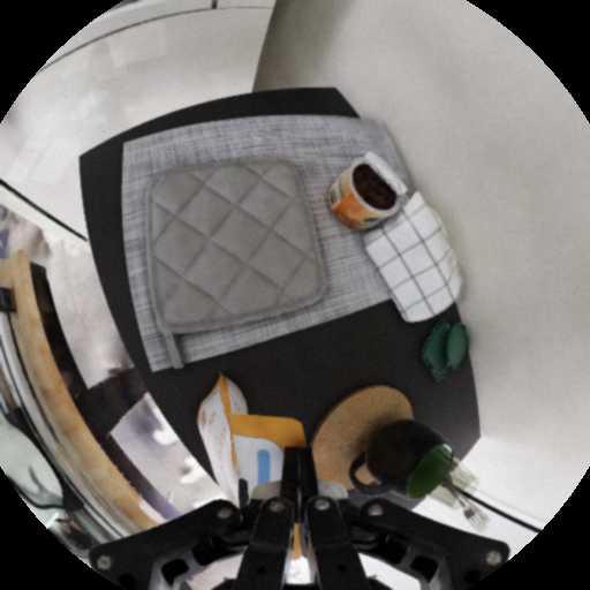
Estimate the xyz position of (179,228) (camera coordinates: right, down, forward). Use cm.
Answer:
(-13.4, -7.7, 24.2)

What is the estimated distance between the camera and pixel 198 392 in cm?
24.5

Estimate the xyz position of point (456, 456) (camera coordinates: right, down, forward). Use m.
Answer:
(0.378, 0.378, 0.363)

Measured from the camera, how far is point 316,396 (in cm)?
28.4

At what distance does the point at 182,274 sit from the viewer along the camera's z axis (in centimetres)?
24.3

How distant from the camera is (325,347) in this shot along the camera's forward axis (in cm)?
29.3

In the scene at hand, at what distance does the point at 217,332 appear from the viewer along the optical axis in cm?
25.6

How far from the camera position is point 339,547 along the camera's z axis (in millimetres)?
37

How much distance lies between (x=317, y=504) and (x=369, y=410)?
268 millimetres

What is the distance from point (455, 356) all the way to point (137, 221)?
21.50 inches

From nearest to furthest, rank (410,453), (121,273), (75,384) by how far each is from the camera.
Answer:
(410,453) < (121,273) < (75,384)

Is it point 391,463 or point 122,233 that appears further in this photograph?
point 122,233

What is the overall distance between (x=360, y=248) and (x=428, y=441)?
270 millimetres

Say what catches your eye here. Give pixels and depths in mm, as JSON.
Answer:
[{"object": "open orange container", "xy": [364, 216], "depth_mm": 275}, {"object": "grey woven placemat", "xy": [323, 149], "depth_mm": 320}, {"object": "dark mug", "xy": [424, 451], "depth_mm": 195}, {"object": "grey quilted pot holder", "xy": [222, 239], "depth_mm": 256}, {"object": "white checkered cloth", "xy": [430, 270], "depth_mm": 282}]

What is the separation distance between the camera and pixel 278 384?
0.27 meters

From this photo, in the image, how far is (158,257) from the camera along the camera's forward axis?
0.776ft

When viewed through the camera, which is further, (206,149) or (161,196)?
(206,149)

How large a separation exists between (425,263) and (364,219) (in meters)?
0.10
